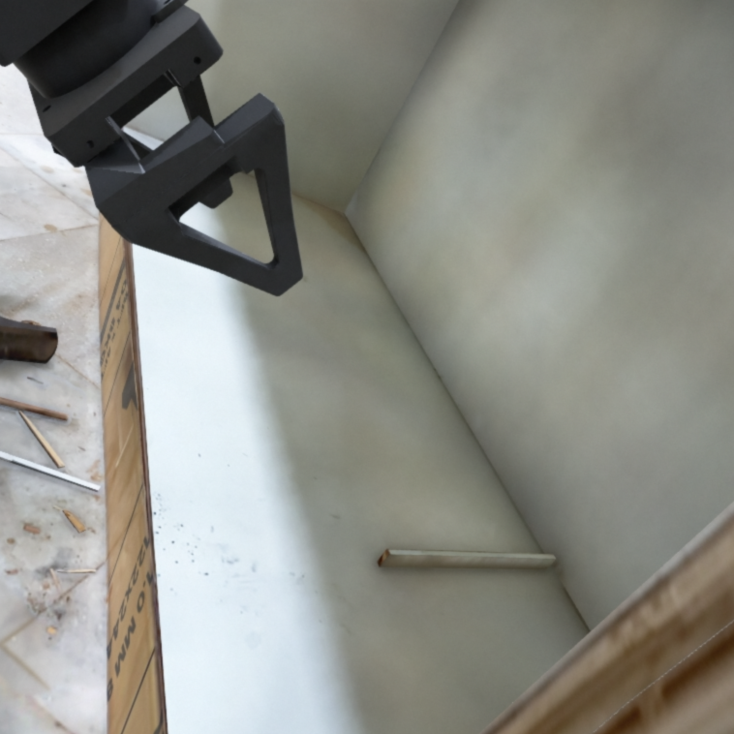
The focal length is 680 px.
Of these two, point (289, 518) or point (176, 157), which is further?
point (289, 518)

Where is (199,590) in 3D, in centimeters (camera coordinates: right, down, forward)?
(-13.2, 17.7, 54.0)

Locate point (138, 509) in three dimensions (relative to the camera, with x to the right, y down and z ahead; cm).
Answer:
(-19.9, 12.5, 59.5)

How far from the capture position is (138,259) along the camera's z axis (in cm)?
90.0

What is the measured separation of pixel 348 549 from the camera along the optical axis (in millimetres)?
661

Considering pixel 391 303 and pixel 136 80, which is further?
pixel 391 303

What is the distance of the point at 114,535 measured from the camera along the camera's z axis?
2.098ft

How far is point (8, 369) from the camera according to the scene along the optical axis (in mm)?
778

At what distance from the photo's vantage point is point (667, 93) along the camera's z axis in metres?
0.827

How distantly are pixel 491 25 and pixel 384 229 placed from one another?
0.399 metres

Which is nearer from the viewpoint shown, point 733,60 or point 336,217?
point 733,60

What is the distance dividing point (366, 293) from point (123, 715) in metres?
0.813

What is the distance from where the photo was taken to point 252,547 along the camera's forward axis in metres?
0.602

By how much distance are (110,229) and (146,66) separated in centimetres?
86.3

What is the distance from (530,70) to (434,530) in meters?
0.734

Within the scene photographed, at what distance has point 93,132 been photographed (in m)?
0.224

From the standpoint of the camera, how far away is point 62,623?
577mm
